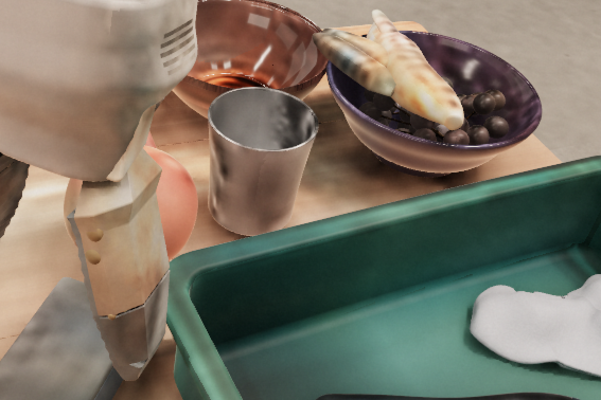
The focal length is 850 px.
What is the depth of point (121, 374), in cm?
38.5
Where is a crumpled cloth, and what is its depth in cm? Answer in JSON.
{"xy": [506, 321], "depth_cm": 52.2}
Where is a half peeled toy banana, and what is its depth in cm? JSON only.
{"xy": [378, 59], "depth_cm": 62.6}
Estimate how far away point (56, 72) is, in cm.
30.1
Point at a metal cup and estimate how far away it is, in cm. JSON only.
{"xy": [259, 161], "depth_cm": 53.6}
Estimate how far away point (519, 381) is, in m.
0.505
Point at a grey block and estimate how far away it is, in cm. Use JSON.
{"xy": [68, 370], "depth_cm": 43.8}
